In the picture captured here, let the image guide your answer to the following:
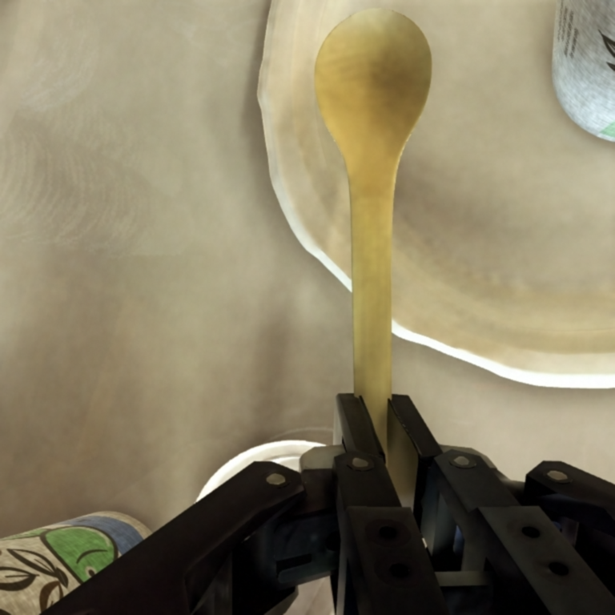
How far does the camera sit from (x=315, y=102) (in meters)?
0.232

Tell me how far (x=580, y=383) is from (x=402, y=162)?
0.344ft

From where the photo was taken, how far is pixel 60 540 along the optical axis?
0.215 meters

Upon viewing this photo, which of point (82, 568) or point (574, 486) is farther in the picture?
point (82, 568)

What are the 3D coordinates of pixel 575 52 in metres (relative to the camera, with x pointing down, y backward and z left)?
(-0.073, -0.174, -0.076)

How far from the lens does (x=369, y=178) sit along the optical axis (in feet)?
0.585

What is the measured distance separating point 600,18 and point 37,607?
8.54 inches

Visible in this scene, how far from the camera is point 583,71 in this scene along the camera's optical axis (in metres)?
0.179

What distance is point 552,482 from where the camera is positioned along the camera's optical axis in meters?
0.123

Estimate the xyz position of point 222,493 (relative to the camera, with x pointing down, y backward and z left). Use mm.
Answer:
(35, -115, 16)

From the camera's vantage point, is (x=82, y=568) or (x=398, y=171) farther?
(x=398, y=171)

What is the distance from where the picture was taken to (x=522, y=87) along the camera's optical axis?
0.230 meters

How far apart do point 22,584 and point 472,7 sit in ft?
0.830

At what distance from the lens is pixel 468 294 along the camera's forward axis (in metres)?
0.226

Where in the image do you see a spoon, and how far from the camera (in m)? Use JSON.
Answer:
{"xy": [375, 100], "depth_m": 0.192}

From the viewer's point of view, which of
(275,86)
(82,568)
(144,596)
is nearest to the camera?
(144,596)

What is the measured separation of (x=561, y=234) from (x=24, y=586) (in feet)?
0.697

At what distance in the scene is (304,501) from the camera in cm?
12.2
